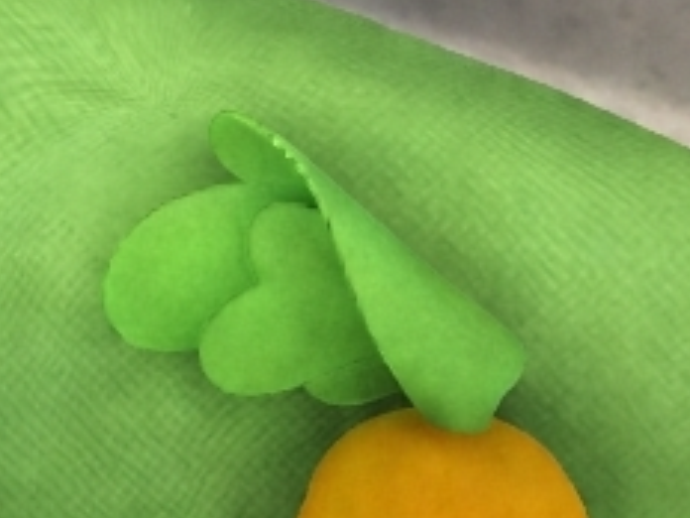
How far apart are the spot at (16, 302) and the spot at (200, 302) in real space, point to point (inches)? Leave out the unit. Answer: 1.1
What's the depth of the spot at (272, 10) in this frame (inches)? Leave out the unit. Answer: 9.2
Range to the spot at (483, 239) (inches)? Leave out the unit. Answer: 8.8
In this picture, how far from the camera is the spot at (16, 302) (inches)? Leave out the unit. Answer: 8.9
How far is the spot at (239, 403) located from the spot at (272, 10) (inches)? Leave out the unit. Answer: 2.4
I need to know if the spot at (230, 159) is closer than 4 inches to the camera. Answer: No.
